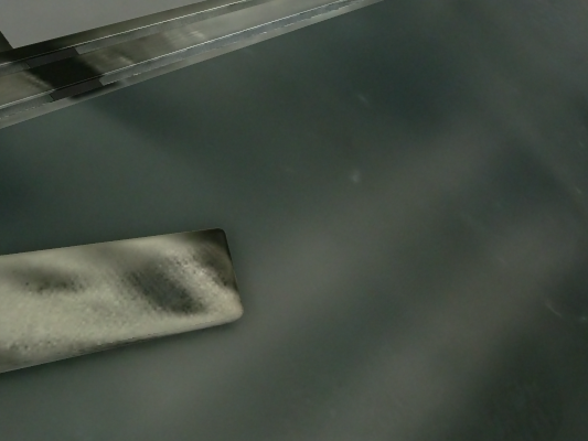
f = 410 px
Query: Does pixel (151, 142) or pixel (258, 397) sit farther from the camera?
Result: pixel (151, 142)
Query: Taking 4.7 in as the threshold, is the mottled cream block at (64, 312) beyond it from the camera? Answer yes or no.
Result: Yes
Query: how far pixel (393, 1) from the mottled cream block at (64, 312)
Answer in inches. Just the number.
Result: 16.0
Query: Pixel (393, 1) and pixel (556, 305): which one is nearer to the camera?
Result: pixel (556, 305)
Query: What's the distance to pixel (185, 277) from the camera position (inches)? Just the number.
Result: 8.4
Query: Pixel (258, 397) to pixel (185, 277), how far (inches)? Just the number.
Result: 2.9
Query: distance camera pixel (554, 54)
Answer in inches. Just the number.
Result: 18.4
Query: distance from camera to pixel (86, 428) (inches)? Just the number.
Result: 7.2
